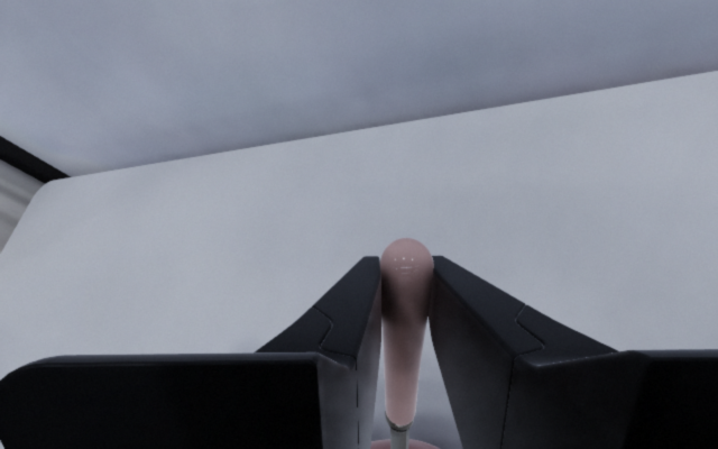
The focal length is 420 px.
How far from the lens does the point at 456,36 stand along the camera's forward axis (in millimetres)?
325

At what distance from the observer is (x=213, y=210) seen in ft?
1.483

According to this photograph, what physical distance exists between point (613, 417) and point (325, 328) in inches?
1.57

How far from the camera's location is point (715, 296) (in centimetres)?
23.7

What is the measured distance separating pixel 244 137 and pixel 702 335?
44.1 cm

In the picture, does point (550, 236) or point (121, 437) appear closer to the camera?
point (121, 437)

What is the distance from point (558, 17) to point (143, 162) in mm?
521

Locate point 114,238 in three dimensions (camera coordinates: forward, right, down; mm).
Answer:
(503, -289, 17)

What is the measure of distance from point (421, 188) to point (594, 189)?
12.6 cm

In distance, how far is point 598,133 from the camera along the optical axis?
312 millimetres

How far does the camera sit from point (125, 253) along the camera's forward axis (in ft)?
1.580

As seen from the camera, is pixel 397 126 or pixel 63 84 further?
pixel 63 84

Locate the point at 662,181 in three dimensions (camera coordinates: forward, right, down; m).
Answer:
(0.278, 0.198, -0.028)

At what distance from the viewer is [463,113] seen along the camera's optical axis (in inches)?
14.67

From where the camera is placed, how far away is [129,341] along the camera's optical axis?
412mm

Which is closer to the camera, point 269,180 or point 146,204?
point 269,180

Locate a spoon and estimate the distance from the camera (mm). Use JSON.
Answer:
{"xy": [406, 331], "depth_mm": 101}

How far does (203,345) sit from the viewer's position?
372mm
